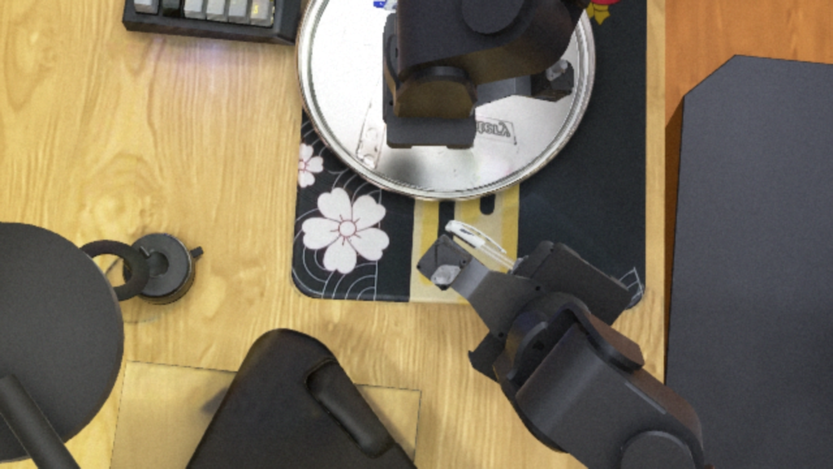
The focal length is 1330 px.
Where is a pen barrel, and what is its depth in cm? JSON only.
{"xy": [505, 261], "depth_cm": 96.4}
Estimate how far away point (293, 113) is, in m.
1.144
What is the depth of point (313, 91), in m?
1.143
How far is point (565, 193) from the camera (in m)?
1.123
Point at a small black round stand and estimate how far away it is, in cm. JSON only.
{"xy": [149, 262], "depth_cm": 109.1}
